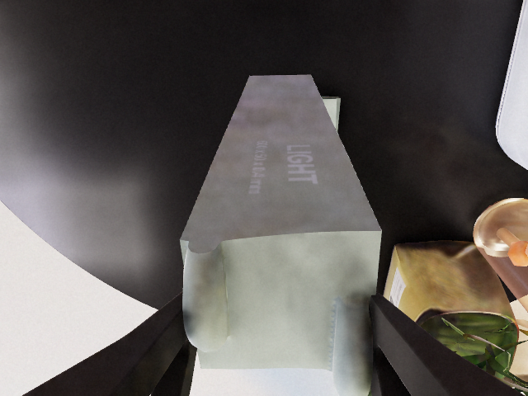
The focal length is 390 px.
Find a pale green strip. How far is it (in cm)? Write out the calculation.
Location: (271, 307)
Endpoints: (184, 226), (381, 239)
Size in pixels = √((381 - 184)² + (239 - 226)²) = 197 px
Physical size ≈ 5.1 cm
Depth = focal length · physical size / size in pixels = 390 · 5.1 / 197 = 10.1 cm
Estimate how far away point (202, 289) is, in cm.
9.3
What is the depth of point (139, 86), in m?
0.359
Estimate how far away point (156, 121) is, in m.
0.373
